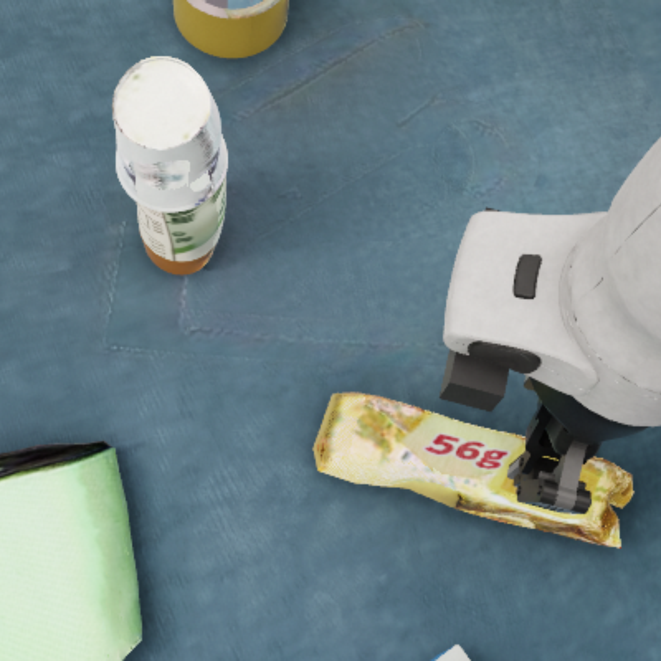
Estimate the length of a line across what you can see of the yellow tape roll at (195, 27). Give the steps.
Physical size ≈ 8.3 cm
Opposite edges: (178, 28), (283, 28)
Apparent size = 283 − 178 = 105 px
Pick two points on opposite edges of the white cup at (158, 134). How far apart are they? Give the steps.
Physical size ≈ 6.1 cm
Opposite edges: (115, 137), (221, 130)
Apparent size = √((221 − 115)² + (137 − 130)²) = 106 px
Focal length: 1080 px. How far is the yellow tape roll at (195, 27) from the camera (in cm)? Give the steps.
Depth = focal length × physical size / apparent size = 1080 × 8.3 / 105 = 85.4 cm
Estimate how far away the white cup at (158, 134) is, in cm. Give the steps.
Depth = focal length × physical size / apparent size = 1080 × 6.1 / 106 = 62.2 cm
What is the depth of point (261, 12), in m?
0.808
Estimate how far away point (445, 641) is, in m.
0.713
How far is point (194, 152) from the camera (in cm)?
61.9
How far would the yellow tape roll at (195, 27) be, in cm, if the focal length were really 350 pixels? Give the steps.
Depth = focal length × physical size / apparent size = 350 × 8.3 / 105 = 27.7 cm
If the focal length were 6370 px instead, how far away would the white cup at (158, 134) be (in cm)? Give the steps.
Depth = focal length × physical size / apparent size = 6370 × 6.1 / 106 = 366.6 cm
